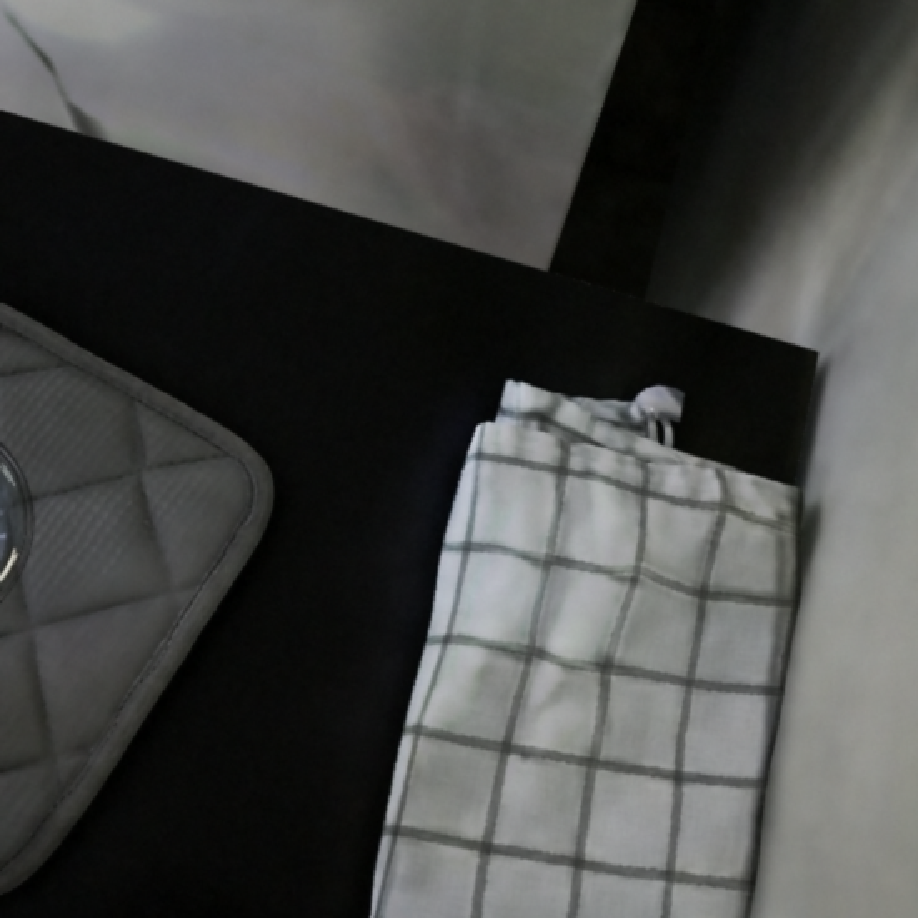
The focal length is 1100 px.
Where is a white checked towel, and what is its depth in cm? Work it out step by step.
Position in the image: (680, 597)
Edge pixels: (424, 645), (779, 716)
Span in the image = sqrt((779 - 424)**2 + (716 - 645)**2) = 362 px
True span ~ 14.9 cm
Distance = focal length * true span / span in the image = 1100 * 14.9 / 362 = 45.3 cm
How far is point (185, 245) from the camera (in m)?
0.493
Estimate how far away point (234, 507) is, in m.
0.455
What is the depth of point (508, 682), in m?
0.445
